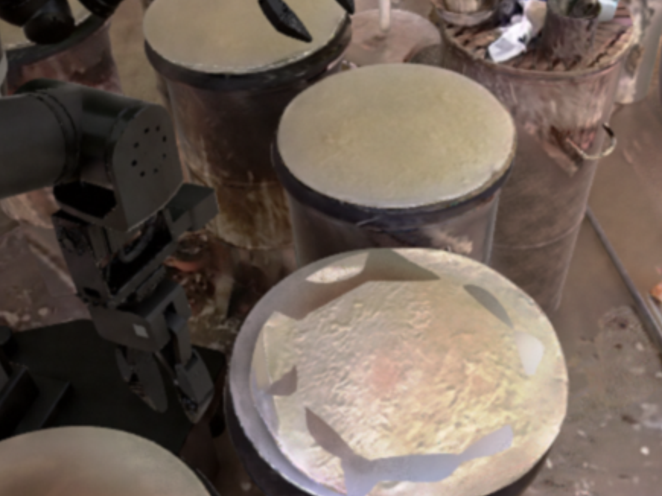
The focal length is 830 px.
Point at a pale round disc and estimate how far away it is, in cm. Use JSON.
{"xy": [436, 137], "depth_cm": 134.5}
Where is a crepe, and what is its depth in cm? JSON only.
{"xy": [394, 396], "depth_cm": 98.8}
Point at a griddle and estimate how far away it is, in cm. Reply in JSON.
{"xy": [437, 467], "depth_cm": 92.6}
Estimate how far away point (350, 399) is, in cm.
98.5
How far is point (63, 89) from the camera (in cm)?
66.2
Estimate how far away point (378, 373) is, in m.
1.012
